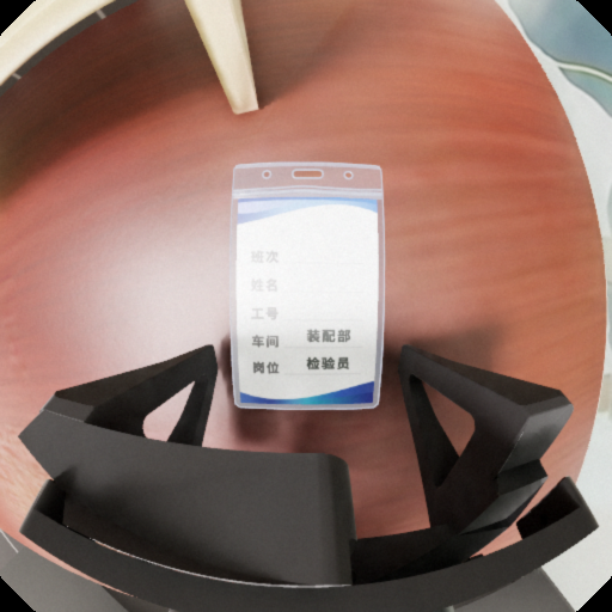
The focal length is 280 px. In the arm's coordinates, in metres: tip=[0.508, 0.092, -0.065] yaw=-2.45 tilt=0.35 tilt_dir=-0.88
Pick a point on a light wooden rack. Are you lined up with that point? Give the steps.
Light wooden rack: at (234, 61)
Where the gripper would land: (308, 355)
Gap right in the image ~ -0.029 m
Gap up in the image ~ 0.124 m
Image right, in the arm's axes = (cos(yaw), sin(yaw)) = (cos(-2.45), sin(-2.45)) = (-0.770, -0.638)
Image up, in the arm's axes = (-sin(yaw), cos(yaw)) = (0.638, -0.770)
Move = gap right * image right + gap up * image up = -0.029 * (-0.770, -0.638) + 0.124 * (0.638, -0.770) = (0.101, -0.077) m
Goal = tip + move = (0.508, 0.092) + (0.101, -0.077) = (0.609, 0.015) m
Distance to move = sqrt(0.101**2 + (-0.077)**2) = 0.127 m
Lined up (within 0.02 m)? 0.127 >= 0.02, so no
